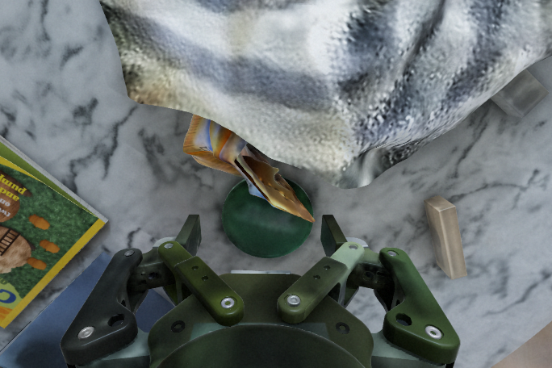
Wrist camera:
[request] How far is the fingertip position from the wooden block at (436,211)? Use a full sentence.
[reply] From the end effector fingertips to the wooden block at (436,211) it is 156 millimetres.
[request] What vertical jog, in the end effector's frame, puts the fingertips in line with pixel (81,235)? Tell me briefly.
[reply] It's 44 millimetres down.
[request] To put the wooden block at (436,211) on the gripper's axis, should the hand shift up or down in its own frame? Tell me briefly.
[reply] You'd move down.
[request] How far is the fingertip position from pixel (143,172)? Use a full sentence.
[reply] From the end effector fingertips to pixel (143,172) it is 122 millimetres.
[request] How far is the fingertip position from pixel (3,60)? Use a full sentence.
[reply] From the end effector fingertips to pixel (3,60) it is 243 millimetres.
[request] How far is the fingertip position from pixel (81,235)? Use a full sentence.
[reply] From the end effector fingertips to pixel (81,235) it is 185 millimetres.
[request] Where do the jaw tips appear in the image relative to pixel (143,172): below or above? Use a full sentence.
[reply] In the image, the jaw tips are below pixel (143,172).
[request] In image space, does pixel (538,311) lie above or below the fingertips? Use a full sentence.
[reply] Pixel (538,311) appears below the fingertips in the image.
